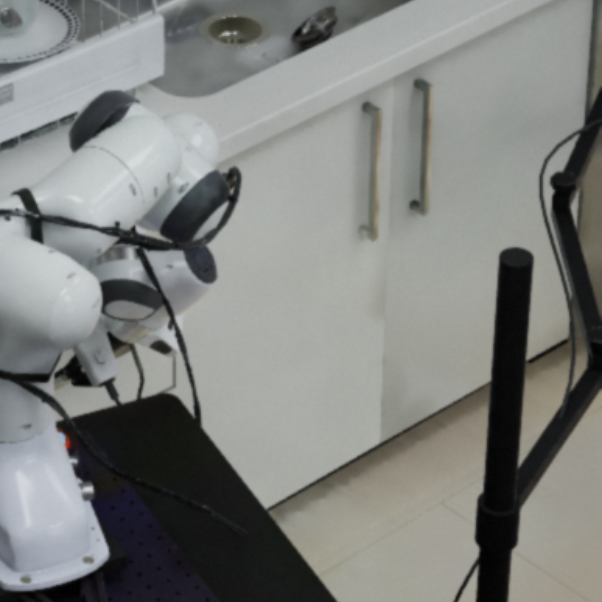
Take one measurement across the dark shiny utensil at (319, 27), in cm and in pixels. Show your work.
True span ≈ 7.9 cm
Endpoints: (297, 44), (337, 14)
Apparent span = √((337 − 297)² + (44 − 14)²) = 50 px
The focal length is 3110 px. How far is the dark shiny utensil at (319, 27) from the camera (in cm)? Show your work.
Depth = focal length × true span / apparent span = 3110 × 7.9 / 50 = 491.4 cm
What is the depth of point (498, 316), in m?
3.01
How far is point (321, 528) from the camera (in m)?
5.10
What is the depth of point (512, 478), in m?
3.12
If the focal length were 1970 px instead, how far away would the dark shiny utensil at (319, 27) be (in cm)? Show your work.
Depth = focal length × true span / apparent span = 1970 × 7.9 / 50 = 311.3 cm
